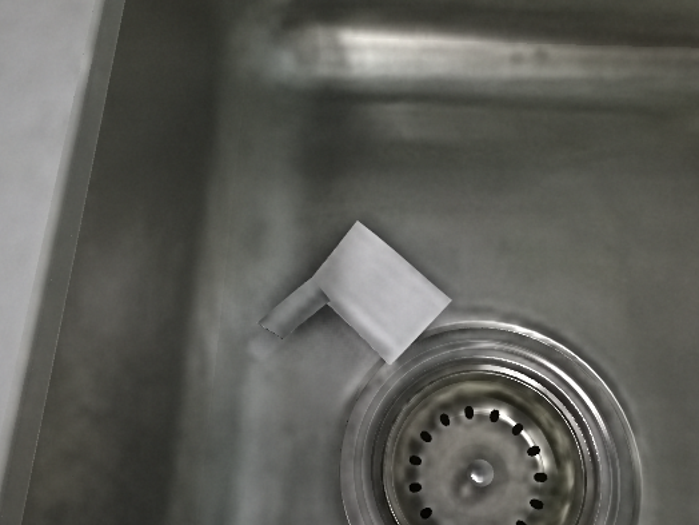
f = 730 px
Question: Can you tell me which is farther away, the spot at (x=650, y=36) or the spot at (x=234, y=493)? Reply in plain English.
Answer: Farther: the spot at (x=650, y=36)

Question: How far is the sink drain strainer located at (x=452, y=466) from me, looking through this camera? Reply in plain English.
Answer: The camera is 303 millimetres from the sink drain strainer located at (x=452, y=466).

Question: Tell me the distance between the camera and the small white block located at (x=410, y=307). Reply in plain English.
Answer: 292 millimetres or so.

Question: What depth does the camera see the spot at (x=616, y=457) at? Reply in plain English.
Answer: The camera is 275 millimetres from the spot at (x=616, y=457).

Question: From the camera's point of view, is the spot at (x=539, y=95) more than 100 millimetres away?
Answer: Yep

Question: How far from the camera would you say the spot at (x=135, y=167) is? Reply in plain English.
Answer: 206 millimetres.

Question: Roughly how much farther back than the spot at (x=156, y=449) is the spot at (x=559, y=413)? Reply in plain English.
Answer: That's about 54 millimetres.

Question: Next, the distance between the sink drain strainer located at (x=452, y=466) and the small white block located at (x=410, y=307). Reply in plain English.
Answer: I'd say 71 millimetres.

